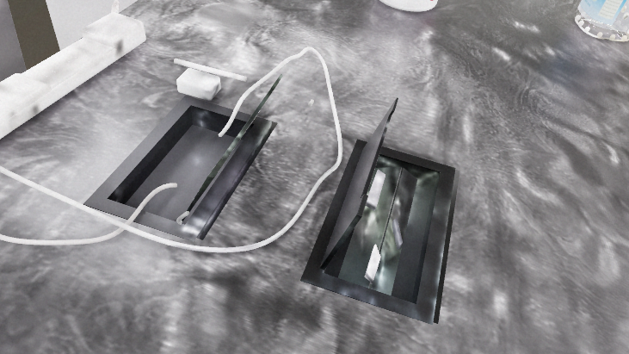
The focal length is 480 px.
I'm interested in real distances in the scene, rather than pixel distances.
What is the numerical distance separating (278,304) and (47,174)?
294 millimetres

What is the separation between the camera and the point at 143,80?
66.1 centimetres

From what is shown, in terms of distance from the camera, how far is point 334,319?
43.4 centimetres

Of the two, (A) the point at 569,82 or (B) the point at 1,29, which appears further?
(B) the point at 1,29

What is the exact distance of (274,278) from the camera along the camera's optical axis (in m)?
0.458

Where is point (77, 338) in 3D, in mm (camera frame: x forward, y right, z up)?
(397, -196, -133)

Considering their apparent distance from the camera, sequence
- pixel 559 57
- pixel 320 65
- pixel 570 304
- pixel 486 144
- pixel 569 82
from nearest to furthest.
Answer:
pixel 570 304 < pixel 486 144 < pixel 320 65 < pixel 569 82 < pixel 559 57

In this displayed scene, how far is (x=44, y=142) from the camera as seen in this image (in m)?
0.555

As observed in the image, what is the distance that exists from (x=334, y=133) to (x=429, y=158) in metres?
0.127

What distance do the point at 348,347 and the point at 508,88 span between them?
0.523 metres

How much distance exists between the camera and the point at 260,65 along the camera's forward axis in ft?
2.361

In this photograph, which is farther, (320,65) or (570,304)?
(320,65)

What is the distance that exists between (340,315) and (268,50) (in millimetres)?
465

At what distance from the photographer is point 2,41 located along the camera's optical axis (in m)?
0.959

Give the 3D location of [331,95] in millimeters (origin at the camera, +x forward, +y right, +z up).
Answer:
(614, 22, 105)

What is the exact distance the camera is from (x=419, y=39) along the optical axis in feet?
2.744

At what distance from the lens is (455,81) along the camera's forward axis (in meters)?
0.749
